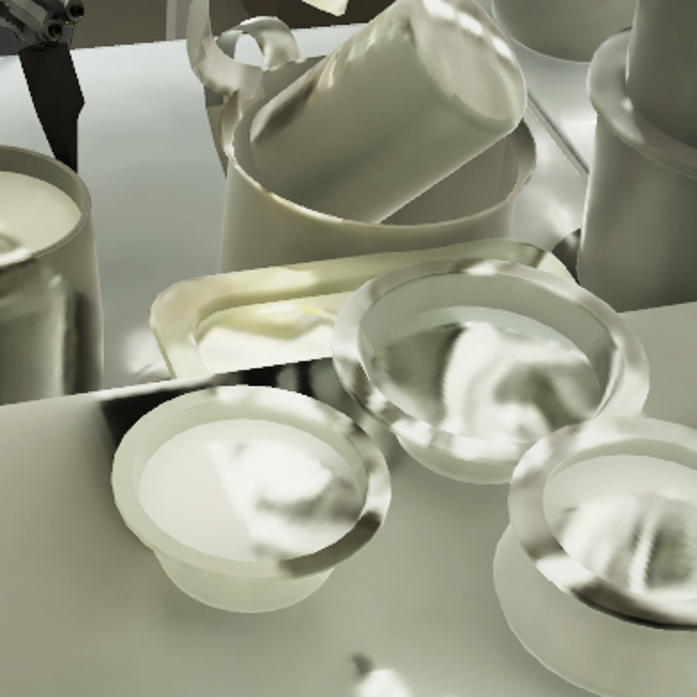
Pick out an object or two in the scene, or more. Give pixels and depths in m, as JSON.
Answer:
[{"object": "small steel jug", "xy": [383, 77], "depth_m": 0.734}, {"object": "metal bowl", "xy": [433, 338], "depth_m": 0.619}, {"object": "small round container", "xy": [272, 460], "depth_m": 0.559}]

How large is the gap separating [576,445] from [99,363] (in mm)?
265

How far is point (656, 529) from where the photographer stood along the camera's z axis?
543 millimetres

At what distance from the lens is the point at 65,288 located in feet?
2.31

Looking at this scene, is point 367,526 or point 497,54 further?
point 497,54

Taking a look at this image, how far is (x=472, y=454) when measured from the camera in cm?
55.7

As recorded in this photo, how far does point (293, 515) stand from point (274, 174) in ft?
0.88

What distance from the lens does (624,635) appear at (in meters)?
0.51

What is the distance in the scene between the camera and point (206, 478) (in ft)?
1.80

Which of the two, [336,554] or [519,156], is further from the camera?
[519,156]

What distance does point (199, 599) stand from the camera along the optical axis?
54.1cm

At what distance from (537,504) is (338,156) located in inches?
10.41

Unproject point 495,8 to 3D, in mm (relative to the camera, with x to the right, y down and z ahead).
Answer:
(91, -210, 1115)

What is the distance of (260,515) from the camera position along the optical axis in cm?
53.9

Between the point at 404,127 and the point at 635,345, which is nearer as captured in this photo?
the point at 635,345

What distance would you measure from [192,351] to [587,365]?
153 millimetres

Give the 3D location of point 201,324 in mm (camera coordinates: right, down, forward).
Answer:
(-58, -9, 699)

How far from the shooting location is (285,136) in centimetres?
77.1
